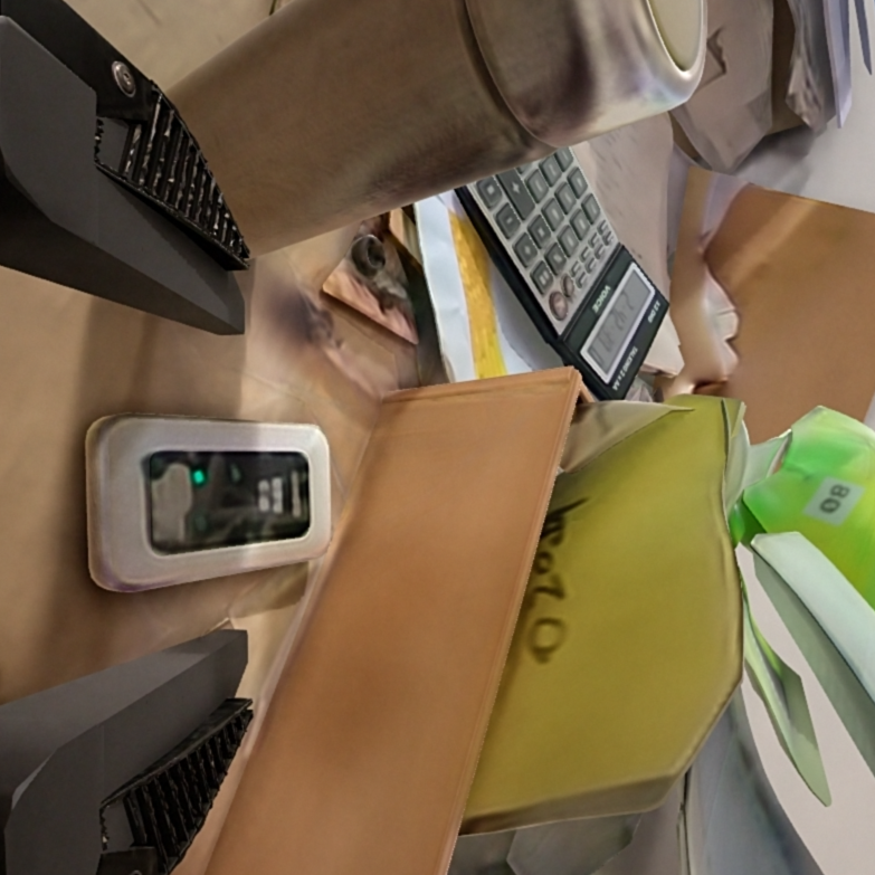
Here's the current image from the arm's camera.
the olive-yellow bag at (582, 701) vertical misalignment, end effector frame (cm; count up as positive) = -7.1
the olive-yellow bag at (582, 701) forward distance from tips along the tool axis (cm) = 1.8
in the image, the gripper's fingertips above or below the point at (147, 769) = above
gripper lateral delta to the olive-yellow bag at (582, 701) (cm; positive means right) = 9.7
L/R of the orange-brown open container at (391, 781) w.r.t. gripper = right
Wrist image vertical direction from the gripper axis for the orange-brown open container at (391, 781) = down
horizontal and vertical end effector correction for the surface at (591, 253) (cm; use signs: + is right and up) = [10.6, 16.3]
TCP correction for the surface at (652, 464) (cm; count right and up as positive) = [12.4, 0.7]
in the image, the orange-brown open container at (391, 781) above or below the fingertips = below
